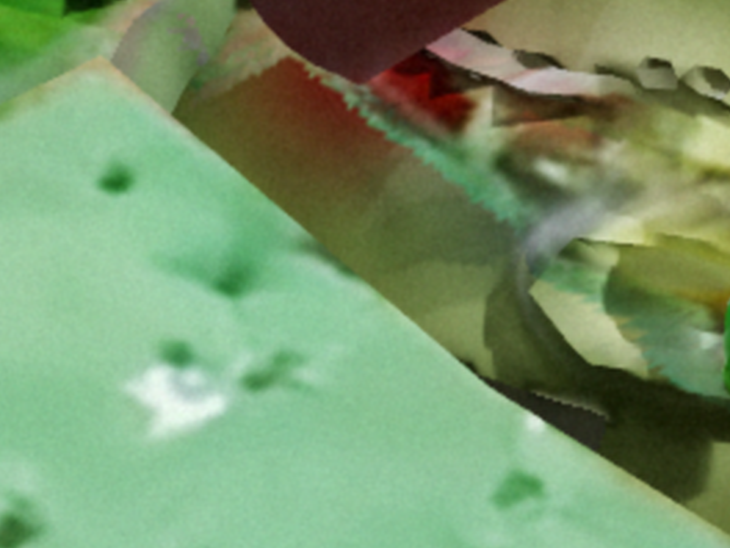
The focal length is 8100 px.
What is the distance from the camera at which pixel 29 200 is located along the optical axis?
852mm

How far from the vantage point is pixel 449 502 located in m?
0.821

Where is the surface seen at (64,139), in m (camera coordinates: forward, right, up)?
(0.859, -0.032, 0.014)

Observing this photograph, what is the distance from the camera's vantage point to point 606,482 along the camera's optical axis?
824 millimetres

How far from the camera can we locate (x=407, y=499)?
2.695ft

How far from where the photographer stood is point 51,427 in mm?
826

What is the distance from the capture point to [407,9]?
64.6cm

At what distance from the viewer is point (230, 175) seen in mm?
857

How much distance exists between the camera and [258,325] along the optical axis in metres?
0.839

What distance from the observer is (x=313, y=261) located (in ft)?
2.780
